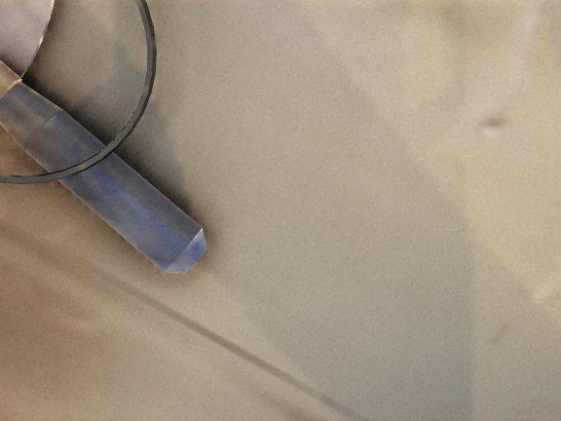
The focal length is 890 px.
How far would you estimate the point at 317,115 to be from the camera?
20.8cm

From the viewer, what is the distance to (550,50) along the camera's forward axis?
201 millimetres

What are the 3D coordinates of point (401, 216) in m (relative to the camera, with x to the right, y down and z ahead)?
(0.029, 0.001, 0.211)

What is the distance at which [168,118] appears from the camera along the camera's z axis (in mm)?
210

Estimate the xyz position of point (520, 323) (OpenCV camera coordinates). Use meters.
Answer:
(0.058, 0.027, 0.214)

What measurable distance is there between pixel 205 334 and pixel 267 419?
27 mm

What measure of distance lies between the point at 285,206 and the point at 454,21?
0.057 metres

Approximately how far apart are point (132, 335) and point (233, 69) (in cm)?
6.9

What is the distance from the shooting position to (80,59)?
208mm

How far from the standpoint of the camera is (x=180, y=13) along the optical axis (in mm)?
205

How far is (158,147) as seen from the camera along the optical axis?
211 mm

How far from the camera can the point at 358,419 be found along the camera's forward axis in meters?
0.222

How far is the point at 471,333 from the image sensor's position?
21.6 cm

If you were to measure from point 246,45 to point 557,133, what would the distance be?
0.075 m
